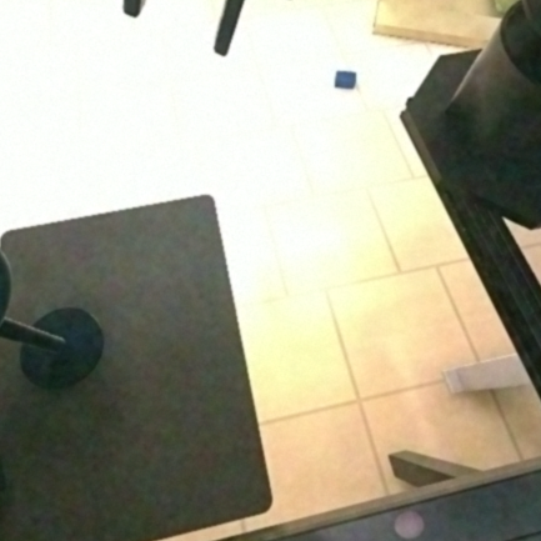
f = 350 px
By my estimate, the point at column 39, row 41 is 55.2 inches from the camera.
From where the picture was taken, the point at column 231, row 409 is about 35.7 inches away.
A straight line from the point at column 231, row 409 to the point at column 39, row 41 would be 64.1 inches long.
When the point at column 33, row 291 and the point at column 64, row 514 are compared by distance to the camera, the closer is the point at column 64, row 514.
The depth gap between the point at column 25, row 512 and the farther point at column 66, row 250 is 9.8 inches.
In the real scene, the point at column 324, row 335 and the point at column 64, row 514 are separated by 29.9 inches, point to point.
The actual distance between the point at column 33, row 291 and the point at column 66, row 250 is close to 5.9 inches.
